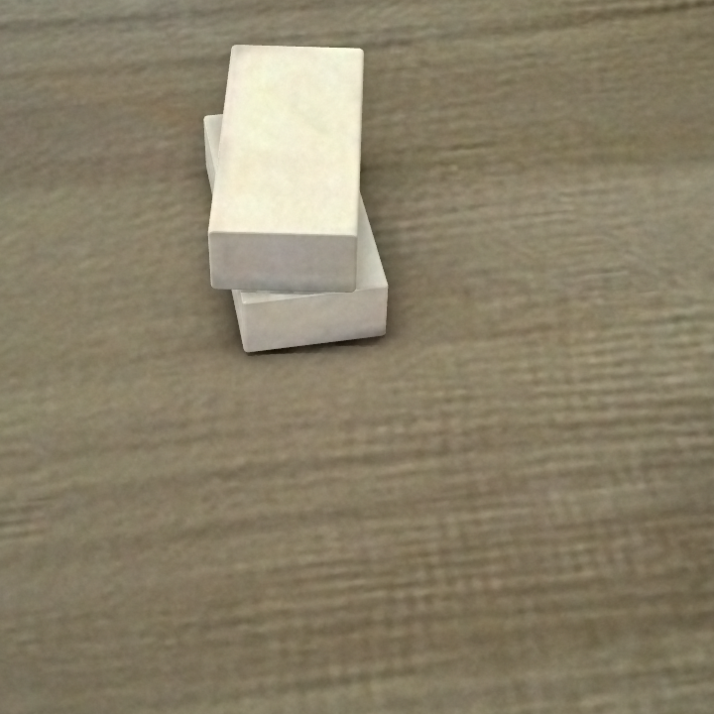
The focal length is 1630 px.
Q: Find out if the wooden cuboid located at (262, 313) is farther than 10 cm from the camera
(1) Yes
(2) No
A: (1)
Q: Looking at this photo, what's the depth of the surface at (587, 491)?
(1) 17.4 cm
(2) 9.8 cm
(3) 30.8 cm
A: (3)
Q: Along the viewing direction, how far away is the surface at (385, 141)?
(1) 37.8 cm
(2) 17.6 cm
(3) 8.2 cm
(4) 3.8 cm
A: (1)
